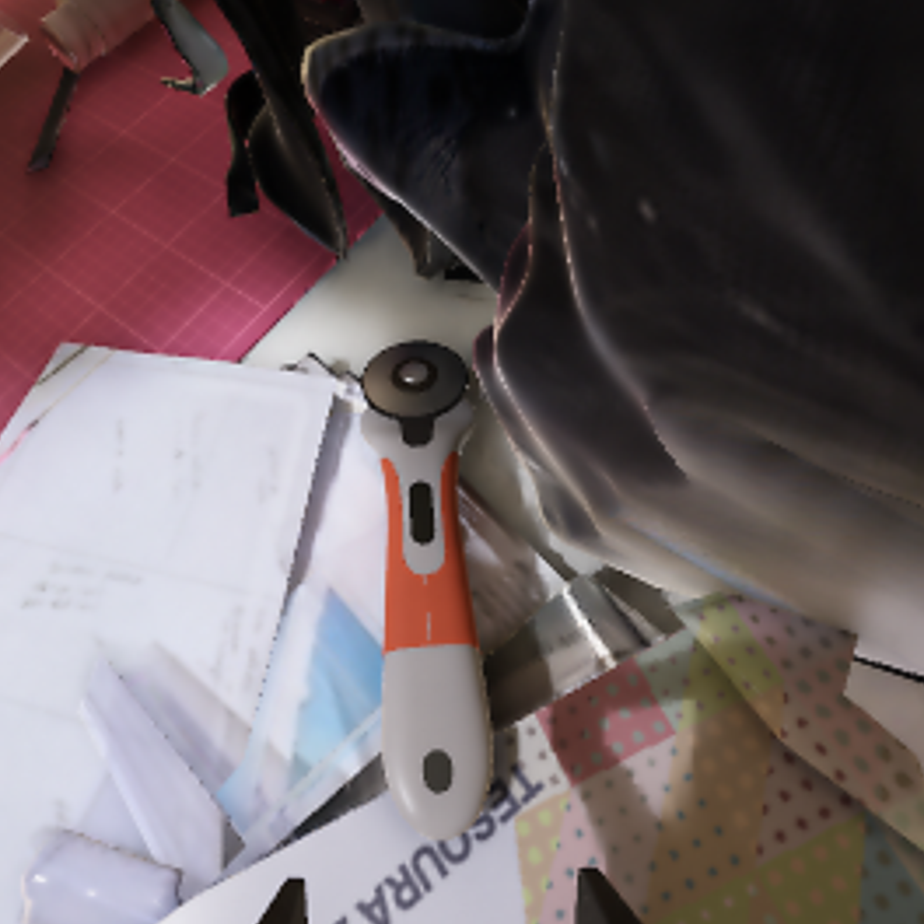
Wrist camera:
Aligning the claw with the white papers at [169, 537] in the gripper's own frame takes 0.102 meters left and 0.013 meters up.
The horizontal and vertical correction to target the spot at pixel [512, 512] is 0.035 meters right and 0.018 meters up.
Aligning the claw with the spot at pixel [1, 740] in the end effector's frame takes 0.148 meters left and 0.045 meters down.
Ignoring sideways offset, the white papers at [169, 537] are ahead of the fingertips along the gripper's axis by 0.129 meters.
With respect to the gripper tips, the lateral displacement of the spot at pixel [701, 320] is 0.039 meters right.
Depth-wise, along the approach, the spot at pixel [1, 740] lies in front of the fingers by 0.089 meters.
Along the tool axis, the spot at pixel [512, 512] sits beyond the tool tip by 0.144 meters.
